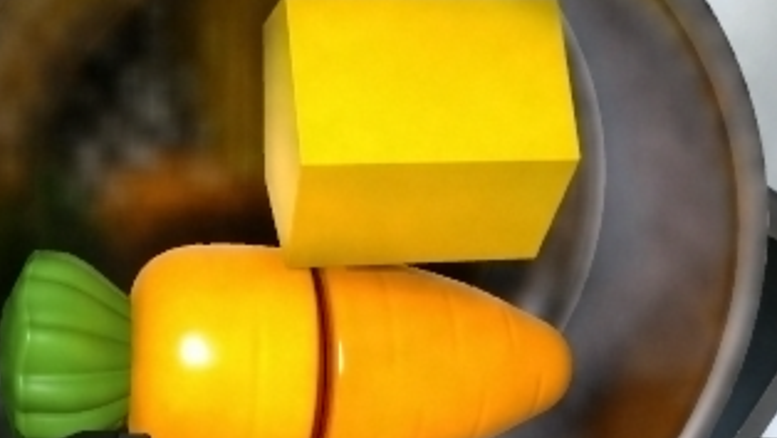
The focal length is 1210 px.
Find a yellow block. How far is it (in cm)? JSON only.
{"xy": [372, 102], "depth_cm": 16.6}
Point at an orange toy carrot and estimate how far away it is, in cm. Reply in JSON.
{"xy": [476, 365], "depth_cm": 18.9}
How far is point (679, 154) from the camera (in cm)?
18.4
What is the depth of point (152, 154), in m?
0.20
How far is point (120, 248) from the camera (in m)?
0.20
